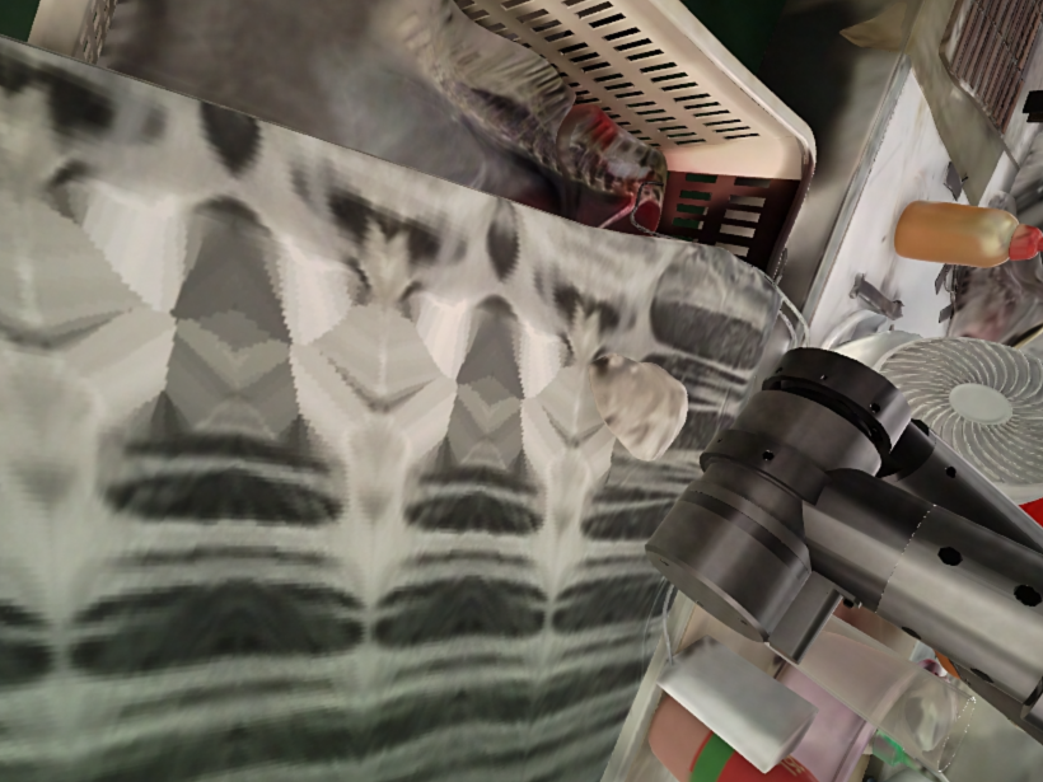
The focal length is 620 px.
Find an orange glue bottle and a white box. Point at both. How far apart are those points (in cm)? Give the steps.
Orange glue bottle: pixel (944, 223), depth ≈ 64.5 cm
White box: pixel (728, 692), depth ≈ 60.3 cm
Difference across the image ≈ 52.3 cm
Depth difference = 64.5 − 60.3 = 4.2 cm
Straight-line distance = √(difference across the image² + depth difference²) = √(52.3² + 4.2²) = 52.5 cm
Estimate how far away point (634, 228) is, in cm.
67.6
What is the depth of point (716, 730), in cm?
58.2
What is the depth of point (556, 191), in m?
0.619
